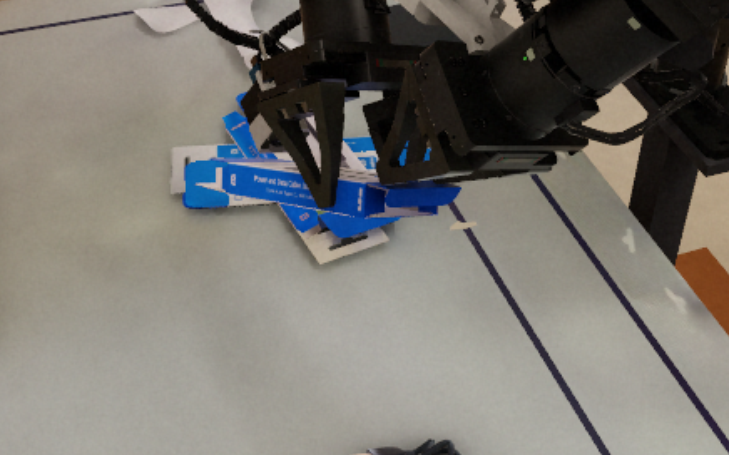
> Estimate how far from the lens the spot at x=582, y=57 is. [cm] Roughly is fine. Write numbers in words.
Fifty-eight centimetres.
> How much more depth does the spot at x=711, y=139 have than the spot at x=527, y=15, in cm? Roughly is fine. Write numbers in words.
Thirty-three centimetres.
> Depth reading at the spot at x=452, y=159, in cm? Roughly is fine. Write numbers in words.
Sixty-three centimetres.
